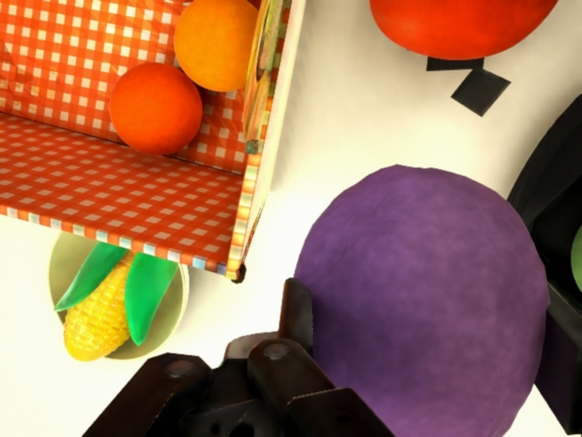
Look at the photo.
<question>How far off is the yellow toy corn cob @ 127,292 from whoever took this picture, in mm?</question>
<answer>311 mm</answer>
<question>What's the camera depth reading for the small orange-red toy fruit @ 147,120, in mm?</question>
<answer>295 mm</answer>
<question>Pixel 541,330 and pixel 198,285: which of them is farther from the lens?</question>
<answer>pixel 198,285</answer>
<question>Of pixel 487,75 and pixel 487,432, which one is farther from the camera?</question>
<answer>pixel 487,75</answer>
